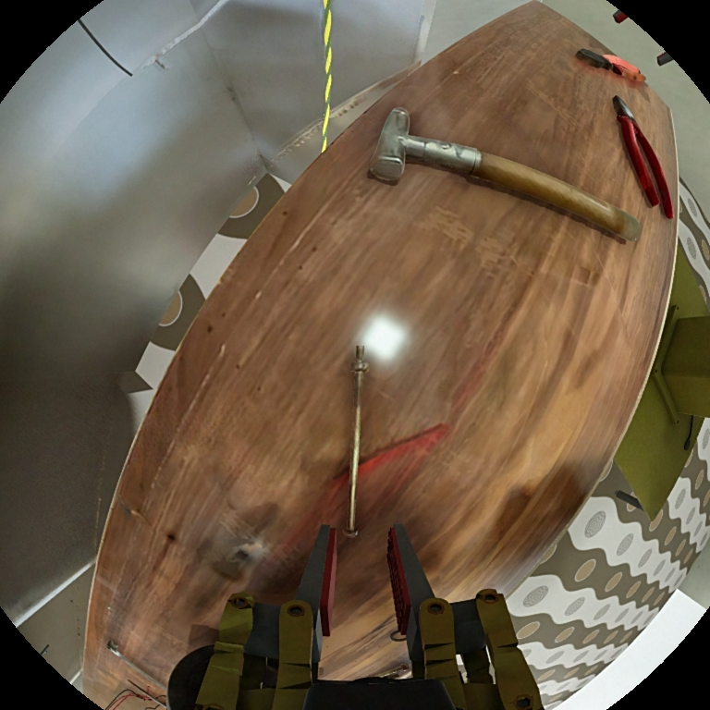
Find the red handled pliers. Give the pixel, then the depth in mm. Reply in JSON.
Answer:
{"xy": [649, 189], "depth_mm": 161}

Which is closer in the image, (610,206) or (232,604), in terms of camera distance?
(232,604)

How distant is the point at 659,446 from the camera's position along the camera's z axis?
1.145 ft

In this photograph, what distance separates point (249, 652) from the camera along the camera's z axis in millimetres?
67

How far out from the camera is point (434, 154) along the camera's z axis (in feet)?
0.51

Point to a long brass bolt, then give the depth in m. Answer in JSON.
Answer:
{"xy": [361, 366], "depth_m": 0.159}

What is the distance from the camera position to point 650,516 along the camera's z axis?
35.0 cm

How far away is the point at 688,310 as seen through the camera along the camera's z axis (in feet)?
1.15

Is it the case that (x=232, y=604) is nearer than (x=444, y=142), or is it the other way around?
(x=232, y=604)

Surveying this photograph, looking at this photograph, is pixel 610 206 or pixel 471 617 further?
pixel 610 206

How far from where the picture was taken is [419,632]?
0.07m

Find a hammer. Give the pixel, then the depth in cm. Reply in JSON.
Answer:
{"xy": [387, 169], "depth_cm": 15.5}

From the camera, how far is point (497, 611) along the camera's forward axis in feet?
0.21

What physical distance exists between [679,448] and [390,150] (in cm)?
78.4

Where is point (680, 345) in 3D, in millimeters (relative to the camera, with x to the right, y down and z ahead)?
(582, -17, 306)

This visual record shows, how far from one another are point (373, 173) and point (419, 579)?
0.21 metres

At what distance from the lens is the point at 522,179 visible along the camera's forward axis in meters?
0.15

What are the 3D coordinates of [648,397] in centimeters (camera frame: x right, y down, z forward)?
(52.4, 7.7, 34.8)

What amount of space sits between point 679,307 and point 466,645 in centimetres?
72.1

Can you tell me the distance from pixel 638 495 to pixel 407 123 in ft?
2.29
